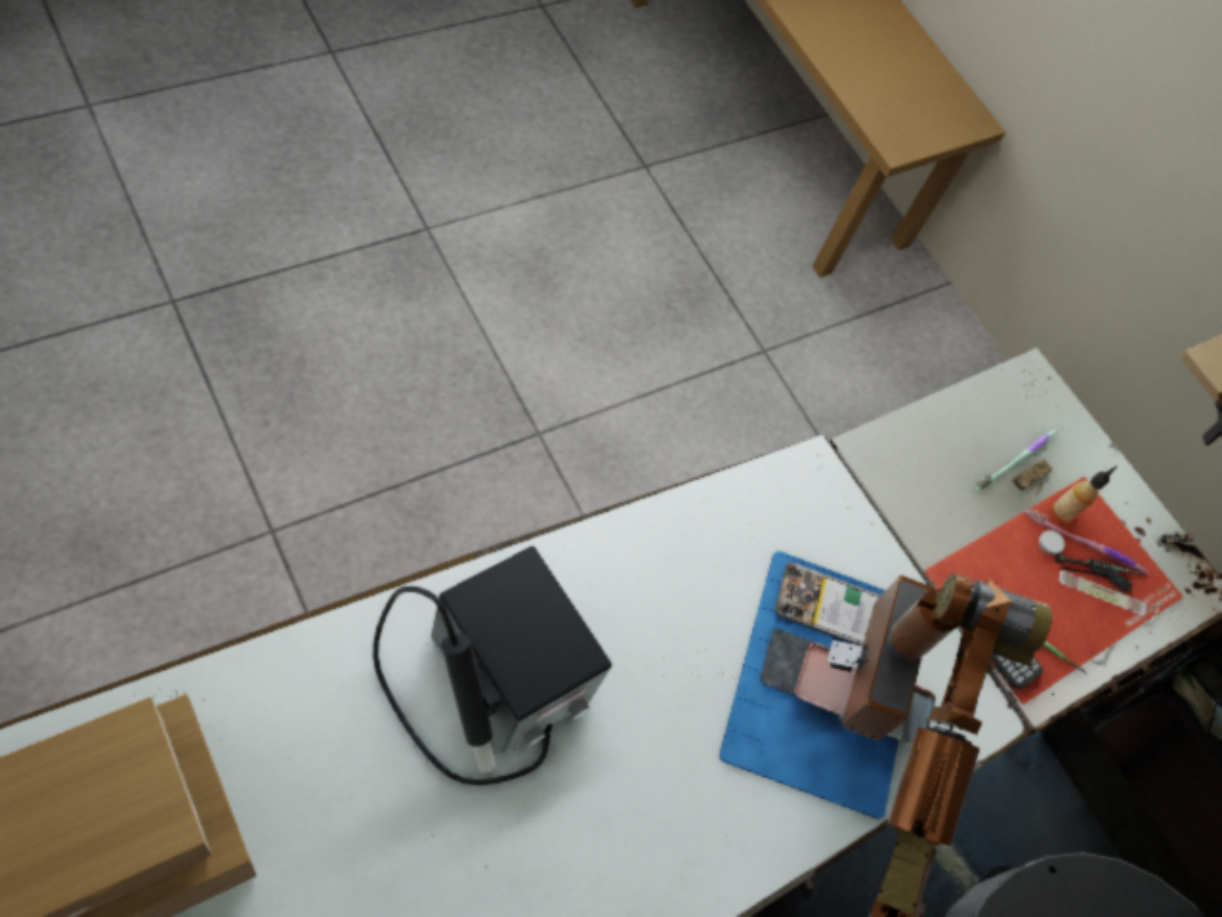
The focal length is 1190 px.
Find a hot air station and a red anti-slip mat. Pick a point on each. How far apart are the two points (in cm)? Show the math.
Hot air station: at (556, 669), depth ≈ 123.5 cm
Red anti-slip mat: at (1081, 629), depth ≈ 151.7 cm
Difference across the image ≈ 65.5 cm
Depth difference = 151.7 - 123.5 = 28.2 cm
Straight-line distance = √(difference across the image² + depth difference²) = √(65.5² + 28.2²) = 71.3 cm
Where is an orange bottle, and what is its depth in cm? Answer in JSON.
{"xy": [1060, 511], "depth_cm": 157.4}
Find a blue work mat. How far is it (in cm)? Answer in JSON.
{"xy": [844, 765], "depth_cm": 137.2}
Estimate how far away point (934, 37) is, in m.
2.795
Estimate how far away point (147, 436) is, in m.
2.434
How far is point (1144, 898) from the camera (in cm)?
200.0
